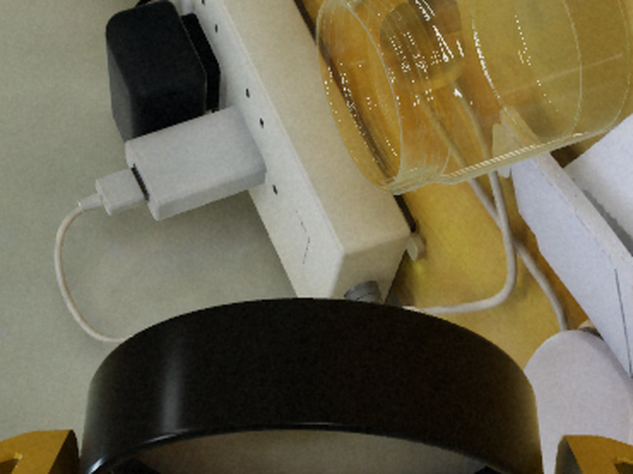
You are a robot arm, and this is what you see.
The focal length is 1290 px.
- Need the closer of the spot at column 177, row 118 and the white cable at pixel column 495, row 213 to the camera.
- The white cable at pixel column 495, row 213.
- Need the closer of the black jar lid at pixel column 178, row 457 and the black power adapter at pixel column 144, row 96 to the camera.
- The black jar lid.
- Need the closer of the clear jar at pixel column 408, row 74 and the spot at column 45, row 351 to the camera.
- The clear jar at pixel column 408, row 74.
